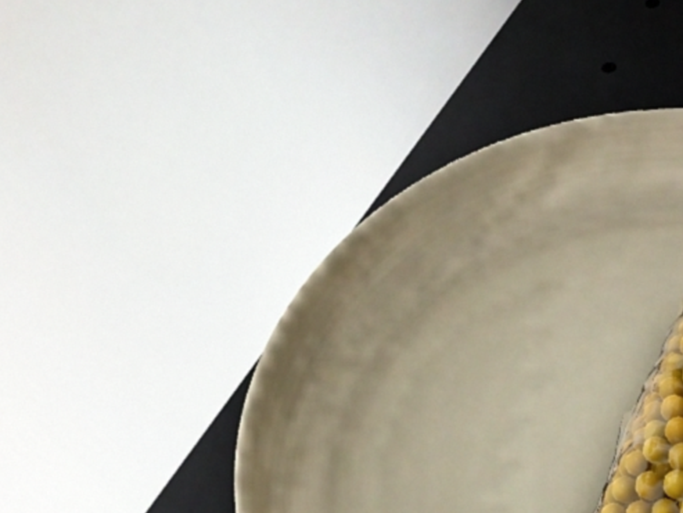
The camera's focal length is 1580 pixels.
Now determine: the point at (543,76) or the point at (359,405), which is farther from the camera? That would be the point at (543,76).
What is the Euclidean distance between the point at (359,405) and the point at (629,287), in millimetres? The distance is about 79 millimetres.
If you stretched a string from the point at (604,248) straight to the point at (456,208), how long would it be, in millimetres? About 42 millimetres.
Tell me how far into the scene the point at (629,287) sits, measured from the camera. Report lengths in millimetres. 423 millimetres, roughly.
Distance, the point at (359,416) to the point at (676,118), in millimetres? 118 millimetres
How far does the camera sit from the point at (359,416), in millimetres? Its depth is about 416 millimetres.
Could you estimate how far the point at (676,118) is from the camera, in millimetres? 427 millimetres.
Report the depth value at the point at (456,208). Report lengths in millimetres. Maybe 437 millimetres.
